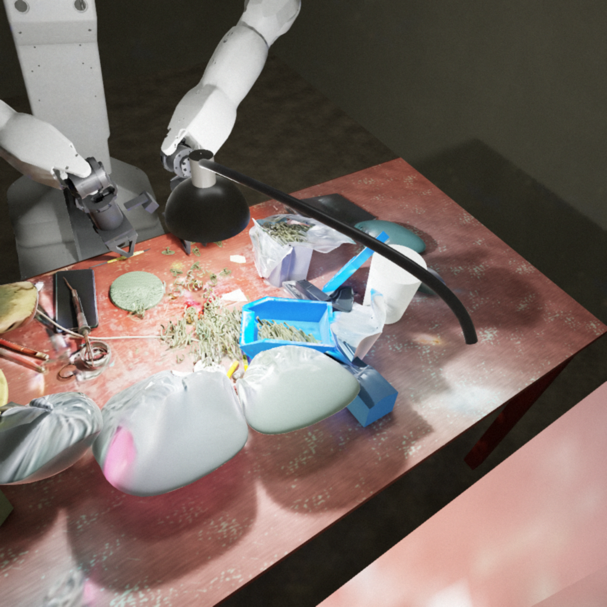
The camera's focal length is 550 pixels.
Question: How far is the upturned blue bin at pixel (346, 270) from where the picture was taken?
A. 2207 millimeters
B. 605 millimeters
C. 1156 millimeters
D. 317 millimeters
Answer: C

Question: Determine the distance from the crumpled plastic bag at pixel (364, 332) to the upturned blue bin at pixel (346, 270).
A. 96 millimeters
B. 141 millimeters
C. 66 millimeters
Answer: B

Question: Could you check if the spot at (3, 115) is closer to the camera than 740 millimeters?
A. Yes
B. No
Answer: B

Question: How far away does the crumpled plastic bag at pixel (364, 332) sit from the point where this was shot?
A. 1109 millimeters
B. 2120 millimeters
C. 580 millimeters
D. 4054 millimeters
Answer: A

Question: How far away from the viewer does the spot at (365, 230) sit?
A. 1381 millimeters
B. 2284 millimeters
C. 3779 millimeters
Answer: A

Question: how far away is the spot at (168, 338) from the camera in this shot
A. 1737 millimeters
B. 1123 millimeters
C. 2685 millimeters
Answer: B

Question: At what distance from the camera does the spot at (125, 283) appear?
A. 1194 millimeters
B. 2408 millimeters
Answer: A

